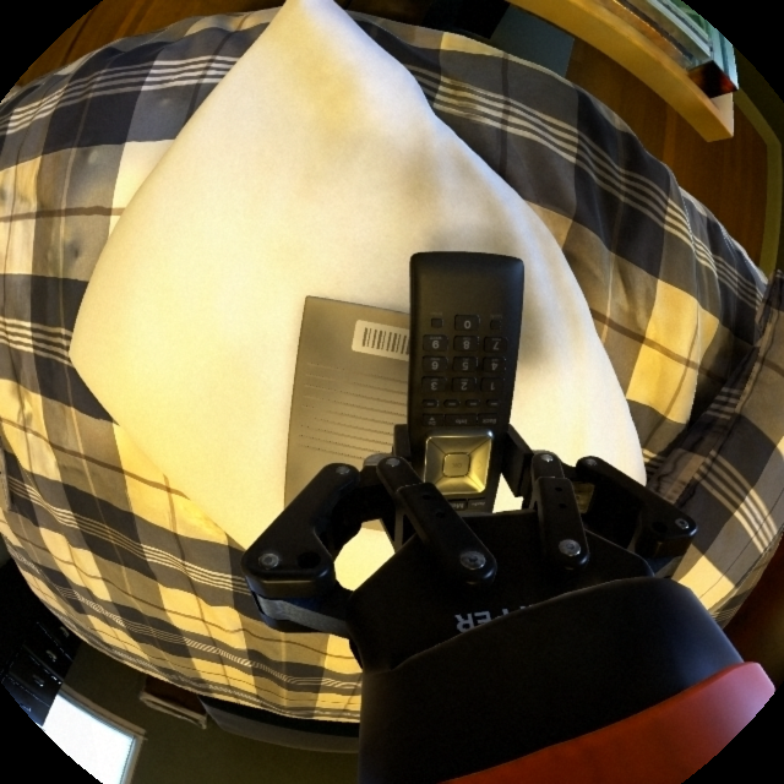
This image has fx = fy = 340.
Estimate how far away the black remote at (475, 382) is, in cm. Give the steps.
True size ≈ 4.8 cm
Edge pixels: (408, 381), (514, 383)
Size in the image = √((514 − 408)² + (383 − 381)²) = 106 px
Depth = focal length × true size / size in the image = 340 × 4.8 / 106 = 15.4 cm
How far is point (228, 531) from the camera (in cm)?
31.0
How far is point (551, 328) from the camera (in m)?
0.225
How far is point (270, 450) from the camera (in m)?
0.246
